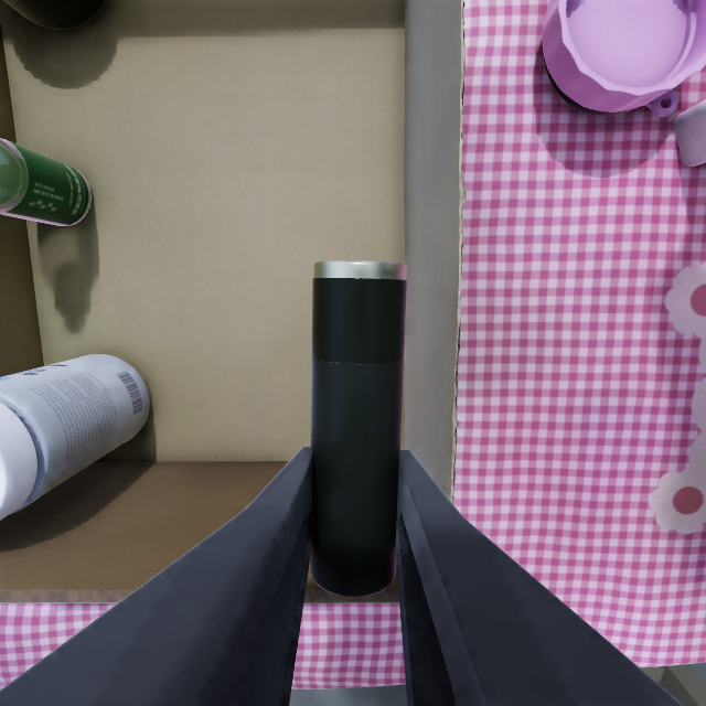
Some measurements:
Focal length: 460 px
Query: What is the forward (approach-axis) distance from the jaw tips to the green dropper bottle located at (60, 194)? No need to be exact.
Result: Approx. 13 centimetres
Query: Do we move right or left to line up with the green dropper bottle located at (60, 194)?
Result: Left
